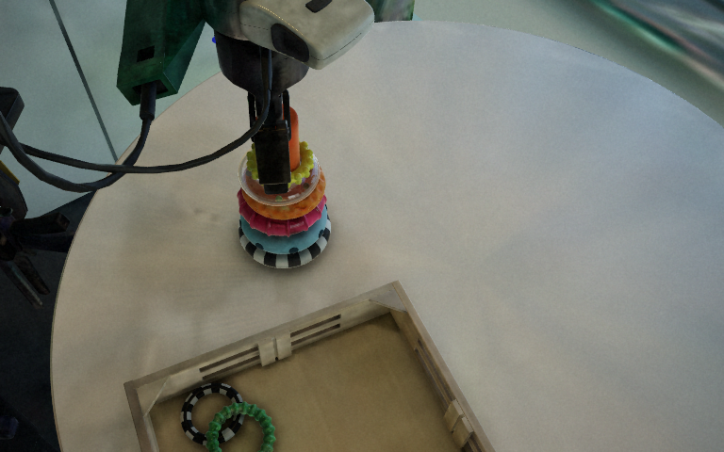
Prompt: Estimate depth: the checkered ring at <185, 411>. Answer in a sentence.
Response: The estimated depth of the checkered ring at <185, 411> from the camera is 60.3 cm.

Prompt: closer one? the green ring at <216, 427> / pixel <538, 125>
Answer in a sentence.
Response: Between pixel <538, 125> and the green ring at <216, 427>, the nearer to the camera turns out to be the green ring at <216, 427>.

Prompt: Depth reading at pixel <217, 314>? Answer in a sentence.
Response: In camera coordinates, pixel <217, 314> has a depth of 67.9 cm.

